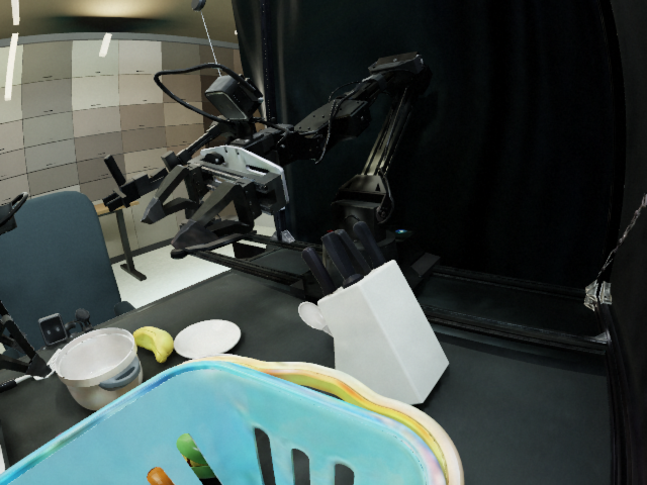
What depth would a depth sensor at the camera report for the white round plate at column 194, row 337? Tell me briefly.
Somewhere near 441 mm.

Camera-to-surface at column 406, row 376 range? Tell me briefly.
It's roughly 276 mm from the lens.

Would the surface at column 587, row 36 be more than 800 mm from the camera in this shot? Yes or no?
no

